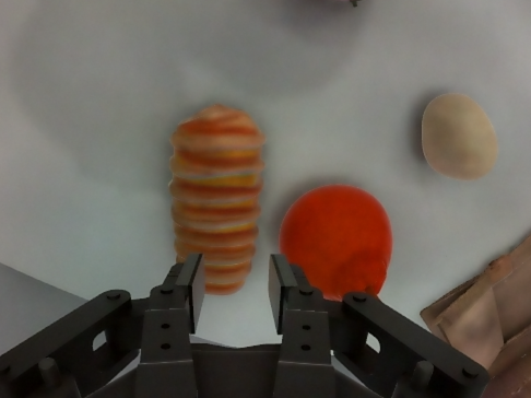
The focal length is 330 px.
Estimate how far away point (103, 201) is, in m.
0.24
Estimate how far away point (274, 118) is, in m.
0.21
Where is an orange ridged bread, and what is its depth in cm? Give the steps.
Location: (212, 214)
Edges: (172, 197), (258, 200)
Apparent size = sqrt((258 - 172)**2 + (200 - 197)**2) = 86 px
Actual size ~ 5.8 cm
Distance from the camera = focal length * actual size / apparent size = 330 * 5.8 / 86 = 22.3 cm
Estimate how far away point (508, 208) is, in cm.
24.8
